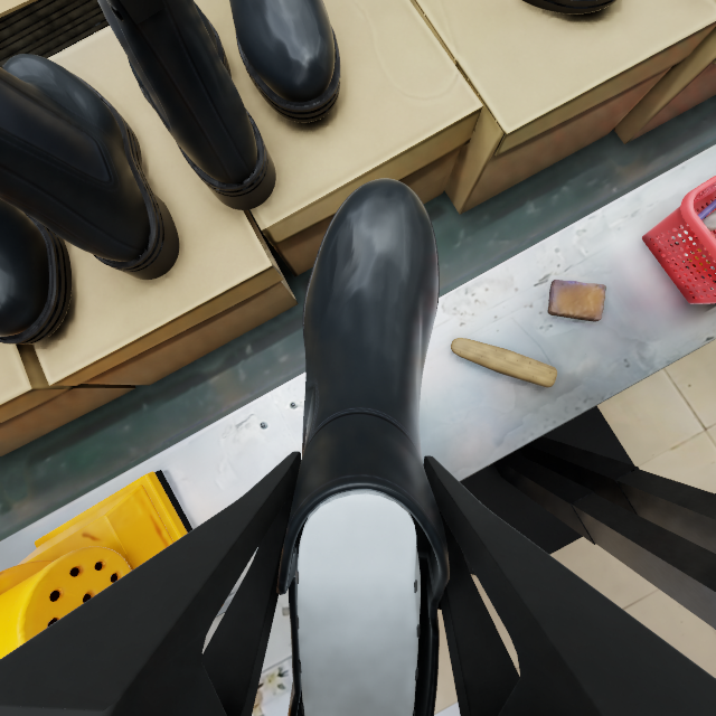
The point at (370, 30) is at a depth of 28 centimetres.
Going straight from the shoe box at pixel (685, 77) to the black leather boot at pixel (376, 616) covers 59 centimetres.
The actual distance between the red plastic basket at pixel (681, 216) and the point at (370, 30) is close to 40 centimetres.
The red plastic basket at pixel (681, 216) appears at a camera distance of 31 centimetres.
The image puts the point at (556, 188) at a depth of 39 centimetres.
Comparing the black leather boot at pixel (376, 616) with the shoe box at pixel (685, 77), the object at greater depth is the shoe box.
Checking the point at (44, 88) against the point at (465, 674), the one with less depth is the point at (465, 674).
